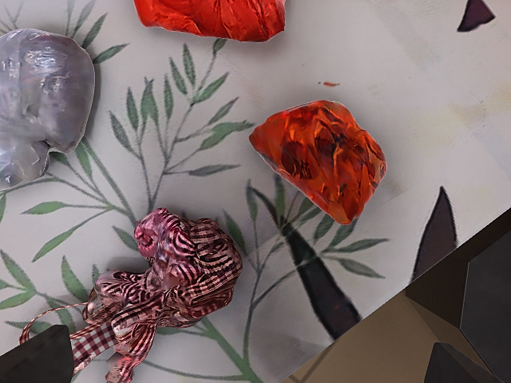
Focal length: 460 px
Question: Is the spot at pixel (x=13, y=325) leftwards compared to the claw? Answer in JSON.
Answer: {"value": true}

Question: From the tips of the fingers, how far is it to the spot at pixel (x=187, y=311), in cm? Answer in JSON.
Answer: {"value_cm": 10.9}

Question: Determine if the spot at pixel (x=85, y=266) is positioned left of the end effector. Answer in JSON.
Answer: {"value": true}

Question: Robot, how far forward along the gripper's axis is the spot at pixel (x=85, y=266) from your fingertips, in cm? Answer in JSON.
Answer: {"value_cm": 11.3}

